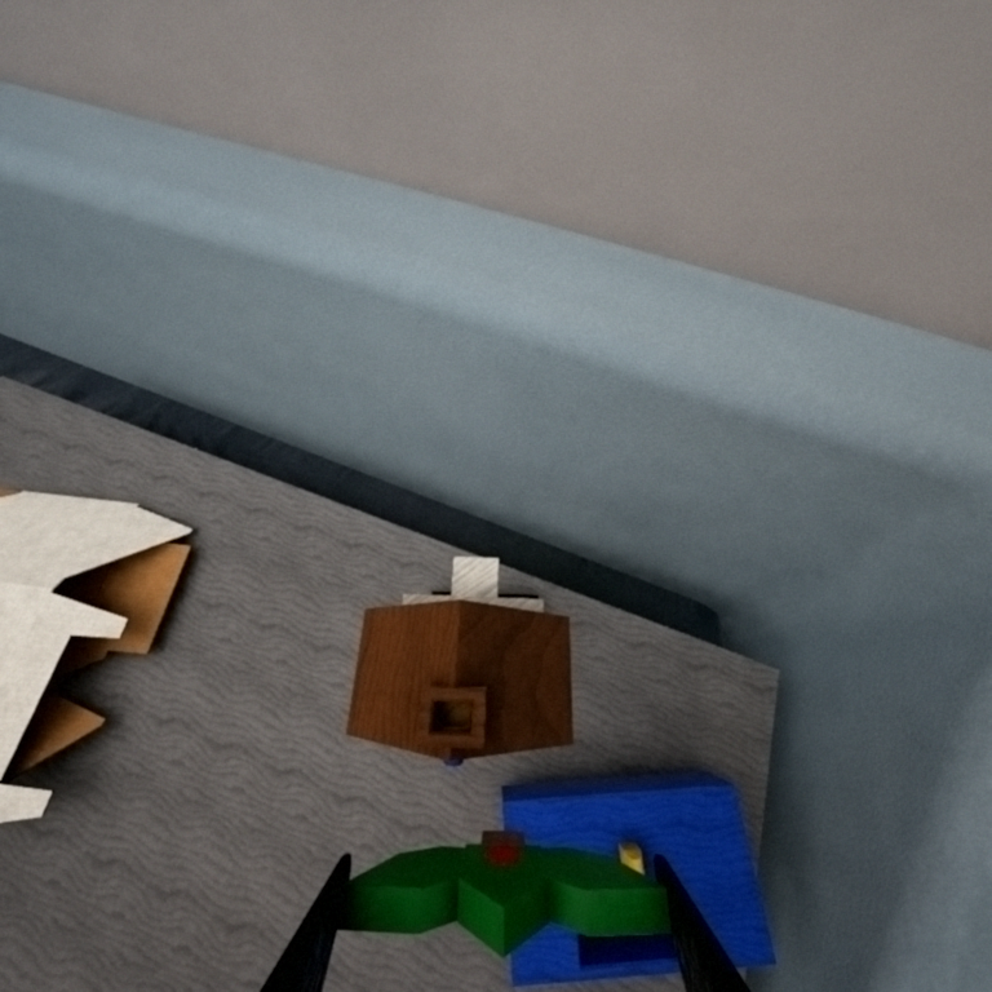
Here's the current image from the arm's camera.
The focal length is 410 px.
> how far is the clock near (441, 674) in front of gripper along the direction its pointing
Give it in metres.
roughly 0.053 metres
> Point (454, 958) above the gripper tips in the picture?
no
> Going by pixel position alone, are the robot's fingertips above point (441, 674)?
no
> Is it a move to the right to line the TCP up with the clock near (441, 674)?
no
